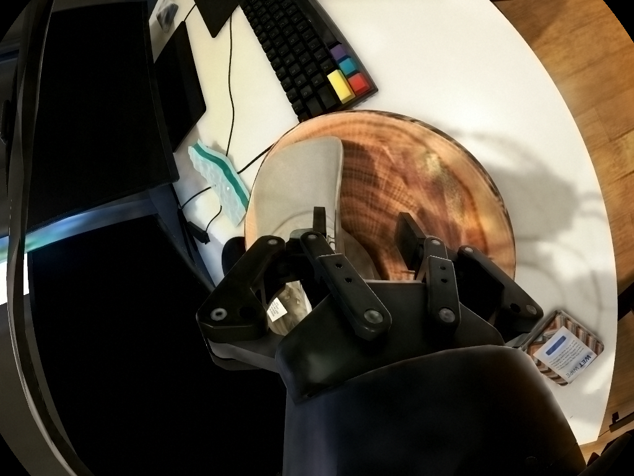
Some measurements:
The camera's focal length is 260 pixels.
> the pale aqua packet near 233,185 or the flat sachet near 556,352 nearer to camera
The flat sachet.
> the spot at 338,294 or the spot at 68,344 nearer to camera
The spot at 338,294.
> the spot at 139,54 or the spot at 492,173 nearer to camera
The spot at 492,173.
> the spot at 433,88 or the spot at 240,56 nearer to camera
The spot at 433,88.
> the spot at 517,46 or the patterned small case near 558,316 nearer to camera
The spot at 517,46.
